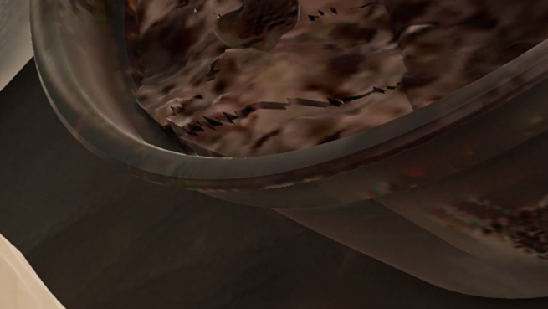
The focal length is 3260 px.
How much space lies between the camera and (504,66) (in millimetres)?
406

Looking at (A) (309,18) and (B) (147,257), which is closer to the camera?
(A) (309,18)

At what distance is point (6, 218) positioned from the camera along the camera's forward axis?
22.78 inches

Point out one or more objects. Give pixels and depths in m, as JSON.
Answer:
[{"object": "round soil container", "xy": [545, 177], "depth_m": 0.427}]

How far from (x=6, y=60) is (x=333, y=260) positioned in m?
0.11

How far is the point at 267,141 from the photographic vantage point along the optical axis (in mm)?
457

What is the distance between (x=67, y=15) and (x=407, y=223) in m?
0.08

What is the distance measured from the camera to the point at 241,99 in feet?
1.53

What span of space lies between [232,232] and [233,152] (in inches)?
2.82

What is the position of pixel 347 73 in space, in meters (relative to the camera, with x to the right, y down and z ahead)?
(0.011, -0.012, 0.471)

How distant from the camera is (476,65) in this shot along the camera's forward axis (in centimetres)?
46.5

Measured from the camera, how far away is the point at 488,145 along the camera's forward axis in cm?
41.7

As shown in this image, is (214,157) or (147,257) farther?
(147,257)

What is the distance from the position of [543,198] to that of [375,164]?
2.5 centimetres

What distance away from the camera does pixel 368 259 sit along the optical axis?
502 mm

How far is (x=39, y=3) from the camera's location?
499mm

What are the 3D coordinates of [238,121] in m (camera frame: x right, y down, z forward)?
(-0.005, -0.005, 0.464)
